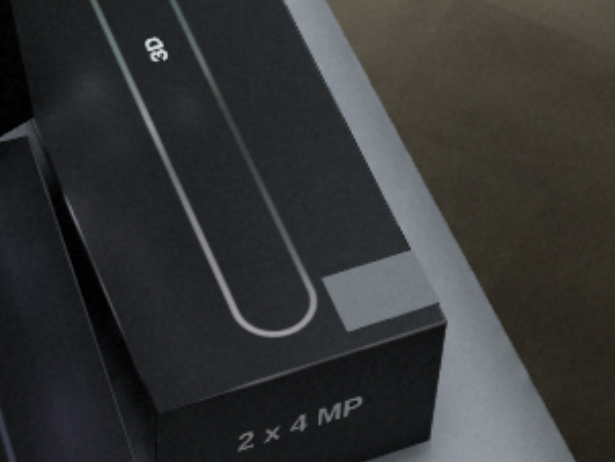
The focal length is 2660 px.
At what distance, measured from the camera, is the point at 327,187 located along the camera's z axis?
891 mm

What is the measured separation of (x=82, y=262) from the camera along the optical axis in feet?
2.907

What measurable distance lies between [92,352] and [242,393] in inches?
1.94

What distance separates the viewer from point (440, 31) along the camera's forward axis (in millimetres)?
1736

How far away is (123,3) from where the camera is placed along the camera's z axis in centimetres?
93.4

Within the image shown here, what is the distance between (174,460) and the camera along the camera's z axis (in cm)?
86.5

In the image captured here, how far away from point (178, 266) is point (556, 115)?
2.815 feet

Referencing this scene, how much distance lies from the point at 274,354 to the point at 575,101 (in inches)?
34.76

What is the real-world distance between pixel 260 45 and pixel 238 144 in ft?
0.143

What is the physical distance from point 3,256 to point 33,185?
0.030 meters

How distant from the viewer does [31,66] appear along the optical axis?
3.005 feet

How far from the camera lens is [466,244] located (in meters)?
1.639

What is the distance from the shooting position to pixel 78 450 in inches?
32.64

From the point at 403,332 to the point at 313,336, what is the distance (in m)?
0.029

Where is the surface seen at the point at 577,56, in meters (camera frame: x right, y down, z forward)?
(0.175, -0.113, 1.729)

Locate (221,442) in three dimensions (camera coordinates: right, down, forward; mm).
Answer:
(-28, 69, 868)

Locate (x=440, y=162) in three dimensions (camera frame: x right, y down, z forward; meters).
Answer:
(0.083, -0.043, 1.675)

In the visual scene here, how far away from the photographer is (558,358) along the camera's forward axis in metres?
1.594
